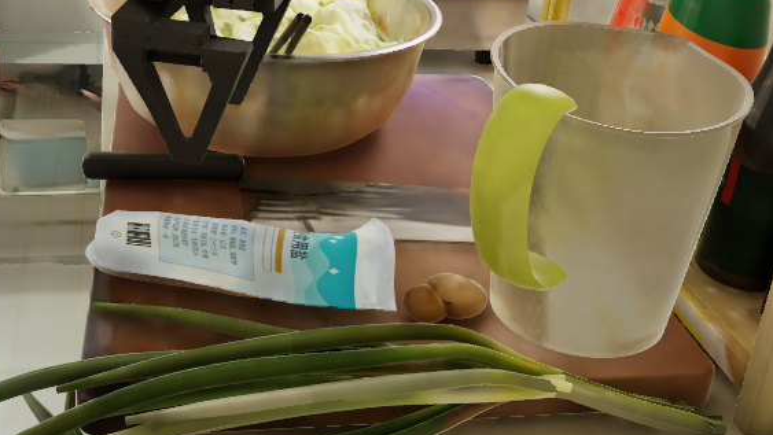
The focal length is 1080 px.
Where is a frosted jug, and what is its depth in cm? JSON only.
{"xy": [600, 135], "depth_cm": 52.5}
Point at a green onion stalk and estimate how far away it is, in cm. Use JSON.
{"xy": [220, 323], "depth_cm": 58.2}
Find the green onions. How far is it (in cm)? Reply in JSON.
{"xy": [240, 369], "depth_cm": 52.5}
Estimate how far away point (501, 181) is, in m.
0.51
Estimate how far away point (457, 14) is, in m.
1.09
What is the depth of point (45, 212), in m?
2.17
